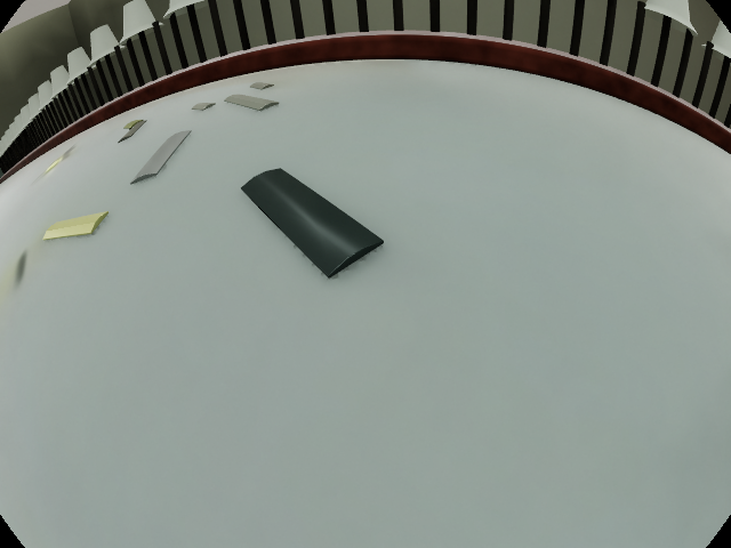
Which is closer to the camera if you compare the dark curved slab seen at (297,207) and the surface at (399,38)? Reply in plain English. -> From the camera's viewpoint, the closer of the dark curved slab seen at (297,207) and the surface at (399,38) is the dark curved slab seen at (297,207).
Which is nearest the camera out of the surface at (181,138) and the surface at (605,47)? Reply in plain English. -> The nearer to the camera, of the surface at (181,138) and the surface at (605,47), is the surface at (181,138).
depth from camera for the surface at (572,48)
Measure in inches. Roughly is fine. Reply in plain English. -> The surface at (572,48) appears at a camera distance of 10 inches.
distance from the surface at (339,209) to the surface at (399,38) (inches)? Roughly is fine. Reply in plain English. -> The actual distance between the surface at (339,209) and the surface at (399,38) is close to 12 inches.
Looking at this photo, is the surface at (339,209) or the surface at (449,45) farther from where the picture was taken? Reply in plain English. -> When the surface at (339,209) and the surface at (449,45) are compared by camera distance, the farther is the surface at (449,45).
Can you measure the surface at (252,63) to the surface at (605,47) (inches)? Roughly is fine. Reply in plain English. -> As the crow flies, the surface at (252,63) to the surface at (605,47) is 20 inches.
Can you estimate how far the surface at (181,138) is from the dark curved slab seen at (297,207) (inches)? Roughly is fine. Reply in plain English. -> As the crow flies, the dark curved slab seen at (297,207) to the surface at (181,138) is 6 inches.
